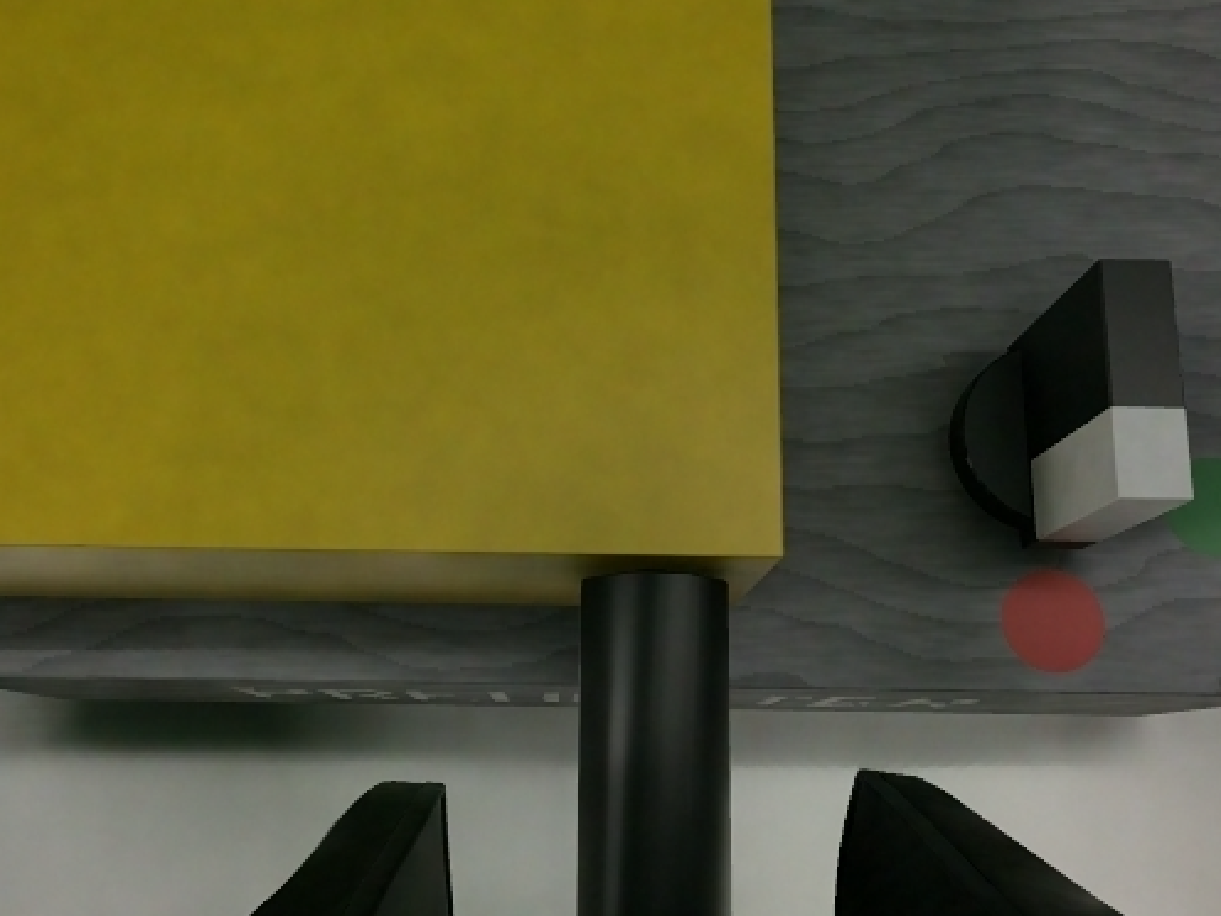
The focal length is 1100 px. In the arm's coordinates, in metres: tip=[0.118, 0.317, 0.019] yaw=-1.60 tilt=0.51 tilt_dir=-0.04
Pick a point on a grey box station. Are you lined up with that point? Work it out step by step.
Grey box station: pixel (880, 176)
Where the gripper would land: (630, 859)
Error right in the picture ≈ 0.036 m
Error up in the picture ≈ 0.088 m
Picture right, in the arm's axes = (cos(yaw), sin(yaw)) = (cos(-1.60), sin(-1.60)) = (-0.029, -1.000)
Picture up, in the arm's axes = (-sin(yaw), cos(yaw)) = (1.000, -0.029)
Move = error right * picture right + error up * picture up = 0.036 * (-0.029, -1.000) + 0.088 * (1.000, -0.029) = (0.087, -0.039) m
Goal = tip + move = (0.118, 0.317) + (0.087, -0.039) = (0.205, 0.278) m
Distance to move = sqrt(0.087^2 + (-0.039)^2) = 0.095 m
Lined up (within 0.02 m)? 0.095 >= 0.02, so no
